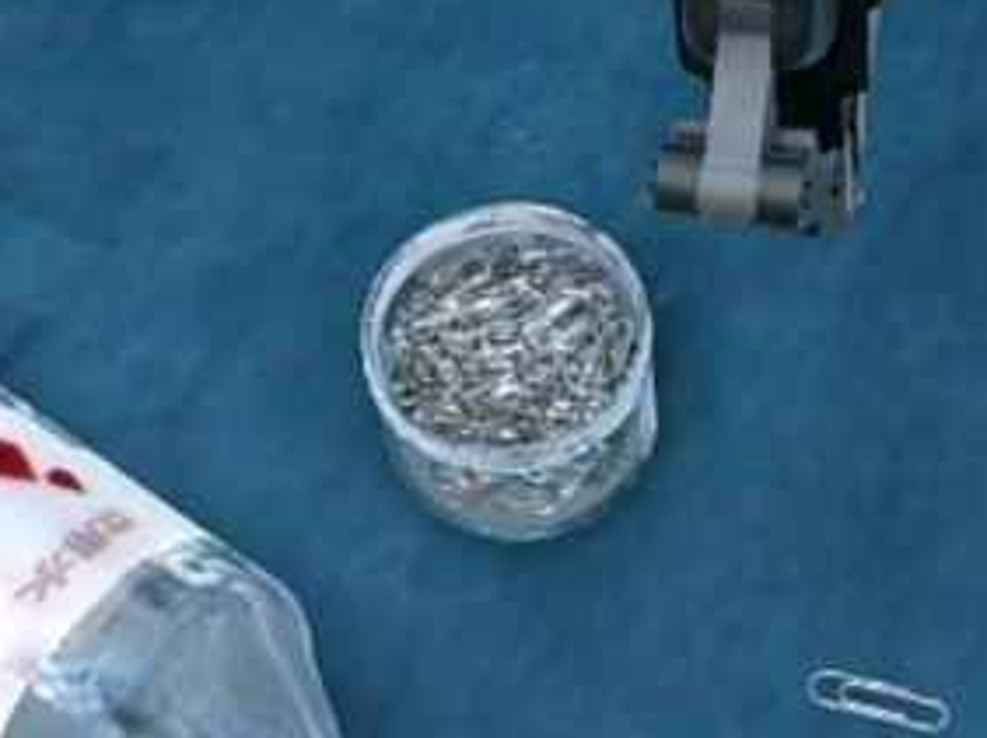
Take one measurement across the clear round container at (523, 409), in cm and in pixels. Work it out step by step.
Real span ≈ 6.8 cm
Edges: (474, 210), (555, 534)
Apparent span = sqrt((555 - 474)^2 + (534 - 210)^2) = 334 px
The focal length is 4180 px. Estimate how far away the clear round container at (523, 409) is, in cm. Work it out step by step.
Distance = focal length * real span / apparent span = 4180 * 6.8 / 334 = 85.1 cm
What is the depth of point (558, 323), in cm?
85.4
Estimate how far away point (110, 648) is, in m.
0.772
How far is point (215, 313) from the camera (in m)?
0.882
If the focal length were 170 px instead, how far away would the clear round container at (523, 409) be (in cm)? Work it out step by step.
Distance = focal length * real span / apparent span = 170 * 6.8 / 334 = 3.5 cm
